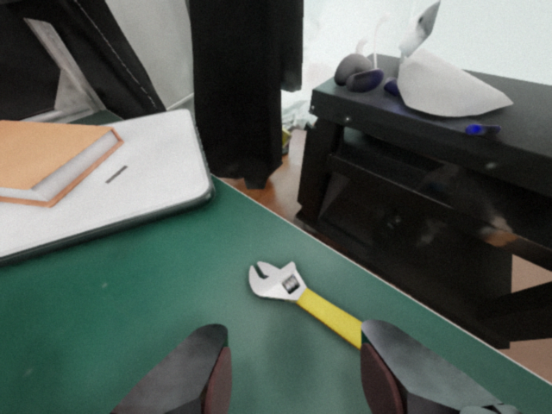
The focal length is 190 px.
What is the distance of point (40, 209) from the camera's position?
0.26m

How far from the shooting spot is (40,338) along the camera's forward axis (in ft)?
0.61

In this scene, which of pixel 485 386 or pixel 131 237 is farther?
pixel 131 237

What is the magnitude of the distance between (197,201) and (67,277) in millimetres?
165

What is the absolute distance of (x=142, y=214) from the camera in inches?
9.93

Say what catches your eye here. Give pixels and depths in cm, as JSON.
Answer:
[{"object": "white laptop", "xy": [177, 166], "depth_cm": 30.8}, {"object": "orange book", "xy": [54, 152], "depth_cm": 29.2}, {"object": "yellow adjustable wrench", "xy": [266, 289], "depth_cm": 20.4}, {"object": "light grey pointed sheet", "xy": [461, 90], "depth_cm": 43.4}]

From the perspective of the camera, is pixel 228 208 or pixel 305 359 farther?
pixel 228 208

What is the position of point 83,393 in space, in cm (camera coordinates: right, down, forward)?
(-16.1, 15.6, 16.3)

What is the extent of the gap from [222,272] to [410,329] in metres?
0.20

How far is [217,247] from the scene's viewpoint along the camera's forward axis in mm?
247

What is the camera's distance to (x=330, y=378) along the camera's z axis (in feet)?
0.56

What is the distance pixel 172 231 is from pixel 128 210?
6.2 centimetres

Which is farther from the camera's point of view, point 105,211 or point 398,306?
point 105,211

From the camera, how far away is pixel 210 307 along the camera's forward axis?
204 mm

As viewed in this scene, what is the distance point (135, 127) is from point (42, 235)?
9.82 inches

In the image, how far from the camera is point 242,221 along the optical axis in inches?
10.72

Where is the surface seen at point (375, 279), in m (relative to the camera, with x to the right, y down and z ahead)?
(0.114, 0.082, 0.223)

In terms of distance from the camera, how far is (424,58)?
577mm
